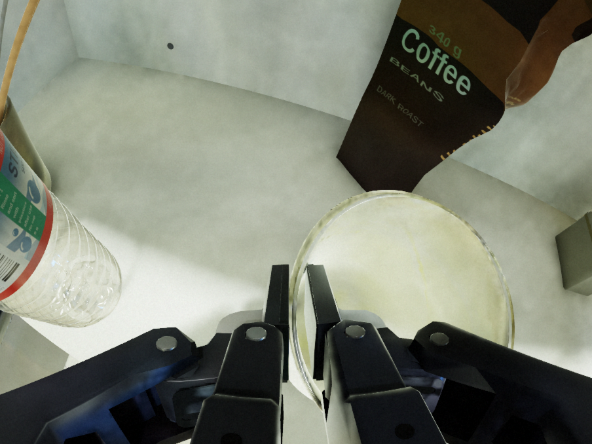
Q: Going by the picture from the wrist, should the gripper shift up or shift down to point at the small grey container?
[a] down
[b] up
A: a
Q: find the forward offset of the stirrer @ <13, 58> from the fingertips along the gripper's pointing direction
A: 0.021 m.
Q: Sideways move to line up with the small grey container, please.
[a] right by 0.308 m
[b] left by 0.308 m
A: a
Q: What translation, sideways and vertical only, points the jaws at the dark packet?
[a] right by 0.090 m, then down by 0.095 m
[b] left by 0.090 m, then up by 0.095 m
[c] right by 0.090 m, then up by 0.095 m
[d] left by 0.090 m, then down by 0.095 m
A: c
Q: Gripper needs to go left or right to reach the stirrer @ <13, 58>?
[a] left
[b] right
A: a
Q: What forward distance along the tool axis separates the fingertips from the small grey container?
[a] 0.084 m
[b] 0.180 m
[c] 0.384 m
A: a
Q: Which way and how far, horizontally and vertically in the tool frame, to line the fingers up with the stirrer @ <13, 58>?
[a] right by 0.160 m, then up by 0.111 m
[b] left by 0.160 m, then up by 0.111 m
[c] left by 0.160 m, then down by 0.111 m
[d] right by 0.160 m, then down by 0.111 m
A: b
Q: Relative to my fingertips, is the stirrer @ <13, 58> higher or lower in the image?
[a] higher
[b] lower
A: a
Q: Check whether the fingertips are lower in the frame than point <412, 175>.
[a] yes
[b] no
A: a
